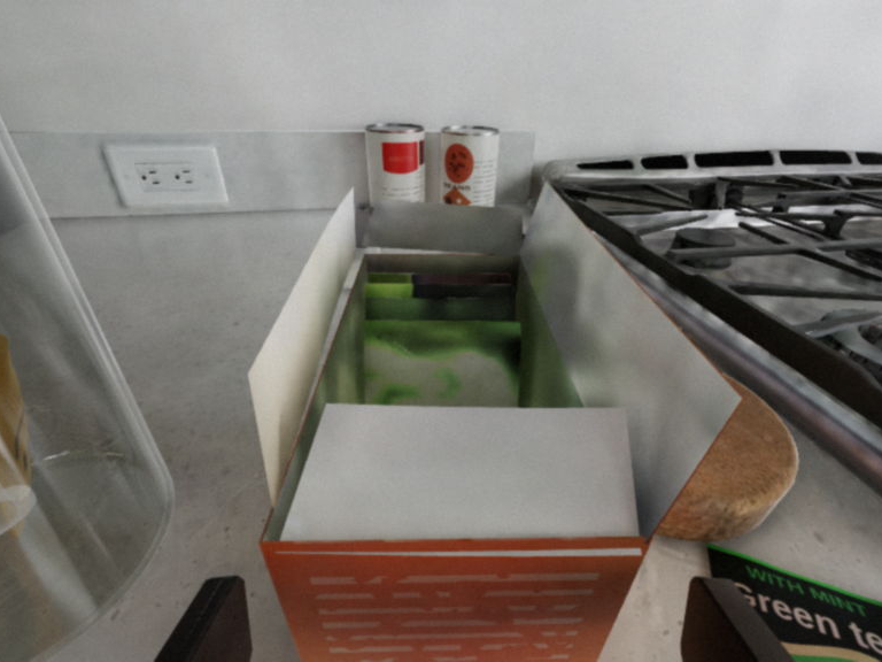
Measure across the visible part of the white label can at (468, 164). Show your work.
Real size ≈ 7.1 cm
Edges: (441, 163), (497, 167)
Size in pixels = √((497 − 441)² + (167 − 163)²) = 56 px
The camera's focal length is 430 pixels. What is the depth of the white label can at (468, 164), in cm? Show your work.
Depth = focal length × real size ÷ size in pixels = 430 × 7.1 ÷ 56 = 54.5 cm
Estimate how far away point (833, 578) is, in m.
0.18
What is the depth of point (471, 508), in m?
0.08
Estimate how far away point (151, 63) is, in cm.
51.4
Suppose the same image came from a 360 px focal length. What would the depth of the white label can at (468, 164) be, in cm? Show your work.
Depth = focal length × real size ÷ size in pixels = 360 × 7.1 ÷ 56 = 45.6 cm
